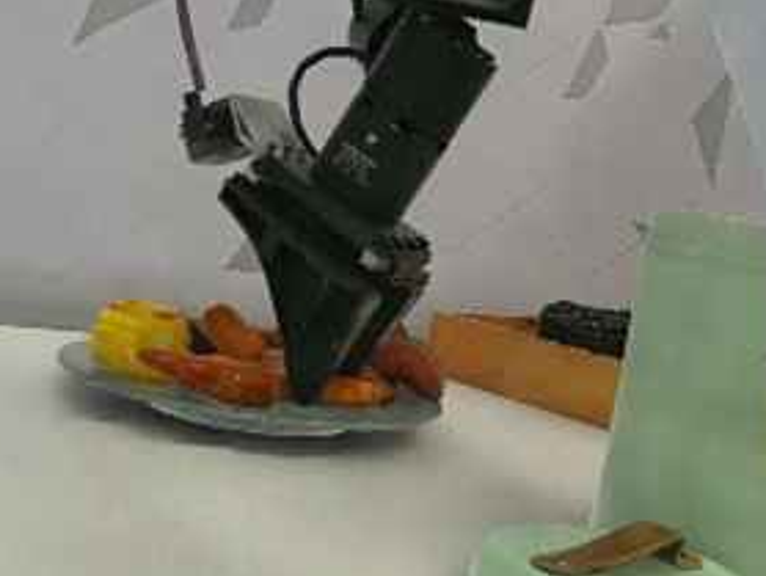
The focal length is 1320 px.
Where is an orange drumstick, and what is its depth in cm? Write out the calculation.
Pixel: (249, 392)
Opposite edges: (140, 363), (277, 391)
Size in the image = √((277 − 140)² + (391 − 363)²) = 140 px
Actual size ≈ 7.2 cm
Distance = focal length × actual size ÷ size in the image = 1320 × 7.2 ÷ 140 = 67.9 cm
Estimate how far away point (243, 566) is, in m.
0.497
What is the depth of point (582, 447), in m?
0.835
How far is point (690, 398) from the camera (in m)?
0.552
